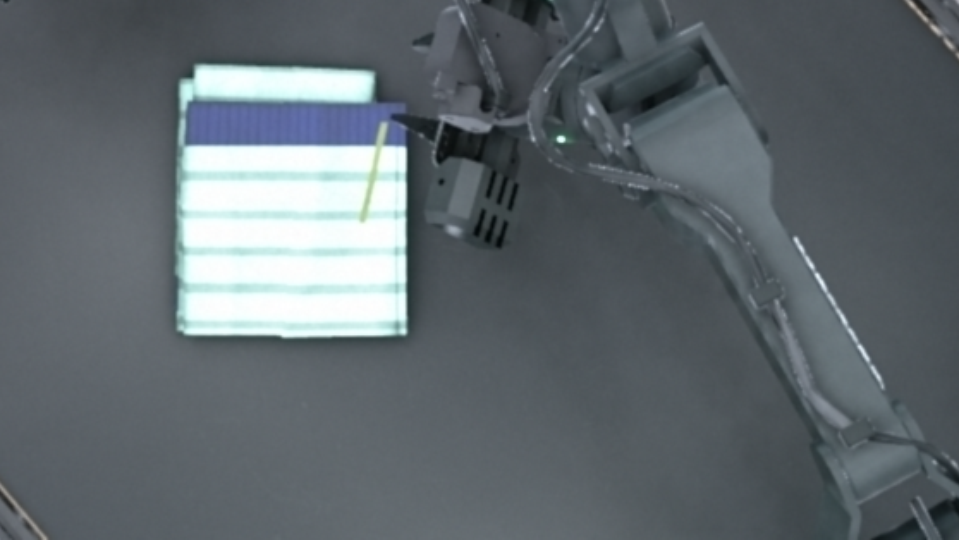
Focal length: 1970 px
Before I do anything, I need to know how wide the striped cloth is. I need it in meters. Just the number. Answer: 0.16
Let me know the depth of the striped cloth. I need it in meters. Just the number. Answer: 1.37
